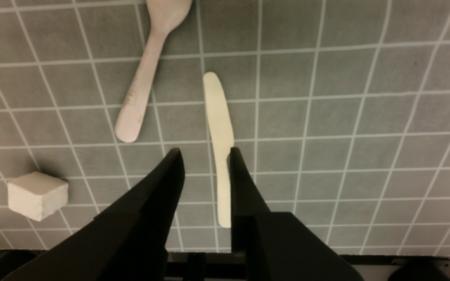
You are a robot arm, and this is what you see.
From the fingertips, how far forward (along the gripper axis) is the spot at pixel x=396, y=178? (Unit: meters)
Around 0.039 meters forward.
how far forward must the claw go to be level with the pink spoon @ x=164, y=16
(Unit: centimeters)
About 7.6 centimeters, forward only.
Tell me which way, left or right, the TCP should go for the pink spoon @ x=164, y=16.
The answer is left.
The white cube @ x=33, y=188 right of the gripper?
no
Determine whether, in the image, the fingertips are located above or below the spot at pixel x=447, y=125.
In the image, the fingertips are below the spot at pixel x=447, y=125.
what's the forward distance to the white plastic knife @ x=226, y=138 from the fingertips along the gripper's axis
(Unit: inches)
Approximately 2.1 inches.
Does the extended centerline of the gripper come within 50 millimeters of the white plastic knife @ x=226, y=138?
yes
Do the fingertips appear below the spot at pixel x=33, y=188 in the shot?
No.
